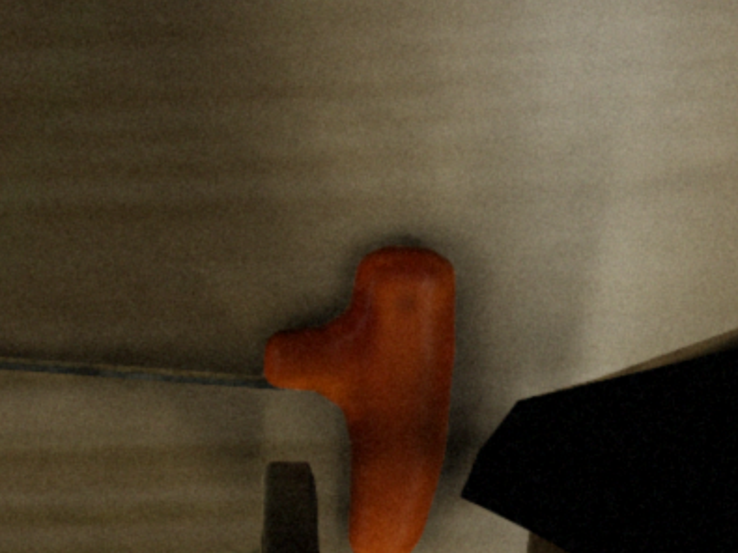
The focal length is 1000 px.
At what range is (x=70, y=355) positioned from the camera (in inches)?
6.73

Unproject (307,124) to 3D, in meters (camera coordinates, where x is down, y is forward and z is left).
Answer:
(-0.024, 0.159, 0.010)

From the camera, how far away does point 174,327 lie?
0.171 meters

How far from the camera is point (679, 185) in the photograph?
170mm

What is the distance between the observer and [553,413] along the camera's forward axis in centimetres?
1.8

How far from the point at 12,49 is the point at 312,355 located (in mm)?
68

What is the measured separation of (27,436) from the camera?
0.579 feet

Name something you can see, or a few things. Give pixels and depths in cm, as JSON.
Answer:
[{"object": "orange hex key", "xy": [385, 331], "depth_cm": 16.4}]

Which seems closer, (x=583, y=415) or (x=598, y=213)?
(x=583, y=415)

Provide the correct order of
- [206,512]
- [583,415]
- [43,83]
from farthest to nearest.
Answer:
[206,512], [43,83], [583,415]

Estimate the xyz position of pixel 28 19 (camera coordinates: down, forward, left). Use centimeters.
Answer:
(-3.9, 14.9, 5.2)

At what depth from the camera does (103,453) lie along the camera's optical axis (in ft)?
0.588

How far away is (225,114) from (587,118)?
5.8 cm

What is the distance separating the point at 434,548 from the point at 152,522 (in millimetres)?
54

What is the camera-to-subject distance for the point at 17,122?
0.154 meters

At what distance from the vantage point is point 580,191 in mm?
169

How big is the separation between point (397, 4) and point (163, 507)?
3.92 inches

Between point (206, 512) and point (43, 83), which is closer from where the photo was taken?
point (43, 83)
